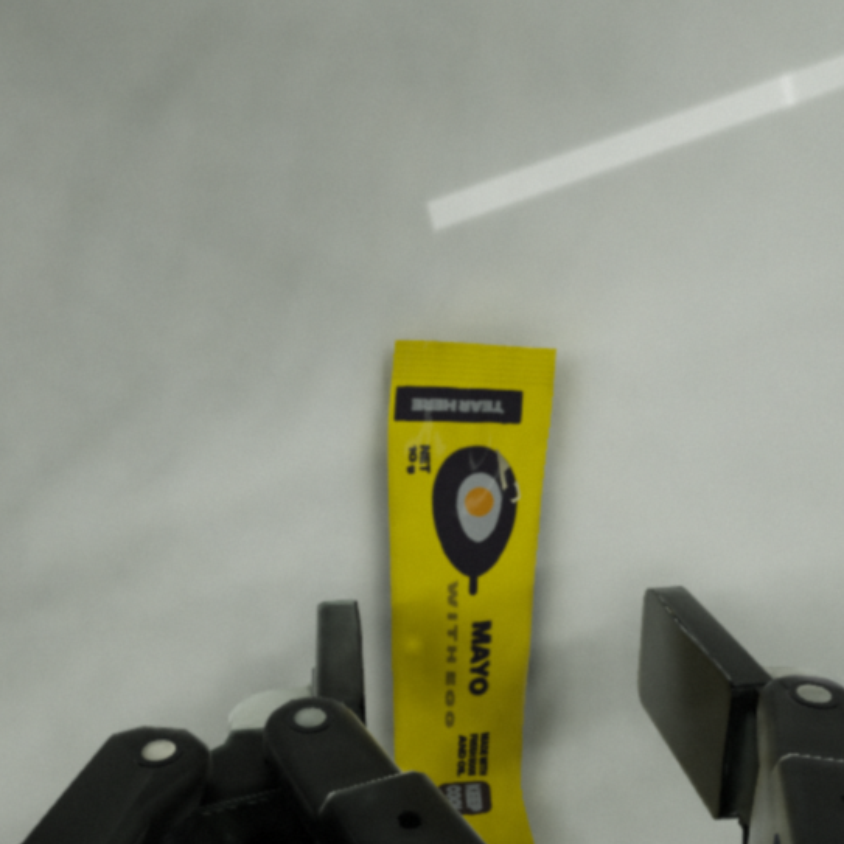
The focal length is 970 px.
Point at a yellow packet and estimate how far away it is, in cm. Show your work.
Pixel: (493, 490)
Edges: (391, 600), (533, 605)
Size in pixels = sqrt((533 - 391)^2 + (605 - 600)^2) = 142 px
Physical size ≈ 2.6 cm
Depth = focal length * physical size / size in pixels = 970 * 2.6 / 142 = 17.8 cm
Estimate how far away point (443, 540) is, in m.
0.175
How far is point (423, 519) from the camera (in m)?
0.174
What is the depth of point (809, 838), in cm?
9.1
